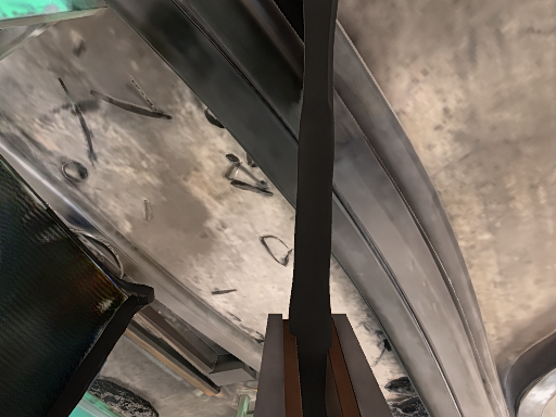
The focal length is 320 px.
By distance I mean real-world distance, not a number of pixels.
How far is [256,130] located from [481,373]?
3.753ft

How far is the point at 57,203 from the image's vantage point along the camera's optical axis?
1083mm

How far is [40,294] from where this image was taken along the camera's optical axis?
11.2cm

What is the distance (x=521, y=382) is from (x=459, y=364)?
0.415m

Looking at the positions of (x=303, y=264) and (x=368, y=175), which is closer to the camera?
(x=303, y=264)

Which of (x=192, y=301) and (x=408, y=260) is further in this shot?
(x=192, y=301)

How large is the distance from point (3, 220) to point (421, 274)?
915 millimetres

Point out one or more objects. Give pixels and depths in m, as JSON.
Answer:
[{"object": "dark scrap strips", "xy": [133, 110], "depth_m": 0.894}]

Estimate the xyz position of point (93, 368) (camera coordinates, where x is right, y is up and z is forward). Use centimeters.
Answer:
(-6.7, -5.9, 11.8)

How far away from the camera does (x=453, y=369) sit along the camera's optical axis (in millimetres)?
1095

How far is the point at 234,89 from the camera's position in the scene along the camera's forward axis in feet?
2.085

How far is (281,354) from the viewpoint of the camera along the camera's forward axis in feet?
0.225

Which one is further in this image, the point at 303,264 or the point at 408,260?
the point at 408,260

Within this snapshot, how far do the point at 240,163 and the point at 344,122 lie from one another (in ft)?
1.241

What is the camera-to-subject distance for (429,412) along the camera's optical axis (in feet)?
4.183

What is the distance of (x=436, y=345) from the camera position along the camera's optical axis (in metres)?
1.035

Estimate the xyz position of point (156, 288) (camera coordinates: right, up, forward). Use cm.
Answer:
(-47.9, -31.6, 127.2)

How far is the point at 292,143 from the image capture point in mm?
690
